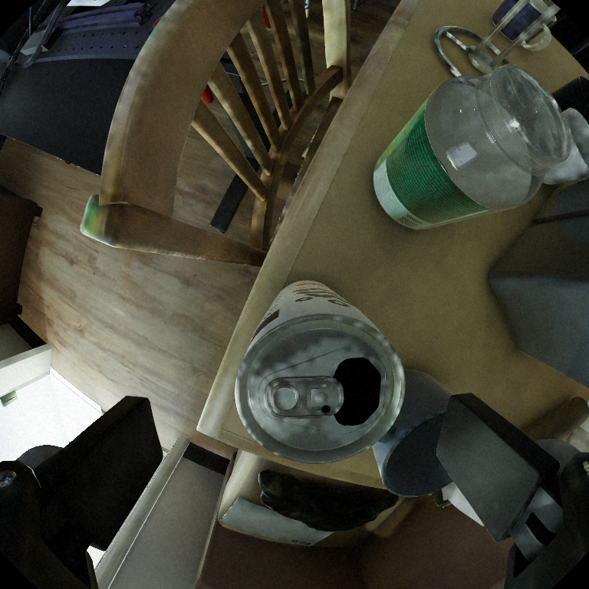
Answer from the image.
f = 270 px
Of the white can at [327, 397] and the chair at [186, 26], the camera is closer to the white can.
The camera is separated from the clear bottle at [461, 150] by 0.092 m.
The 3D distance between the clear bottle at [461, 150] and the chair at [186, 26] comes to 0.196 m.
The difference in camera distance, point [179, 208] minus the black crumpled cloth at [343, 503], is 0.445 m.
Looking at point [191, 271] and the kitchen roll holder at [477, 53], what sits nearer the lens is the kitchen roll holder at [477, 53].
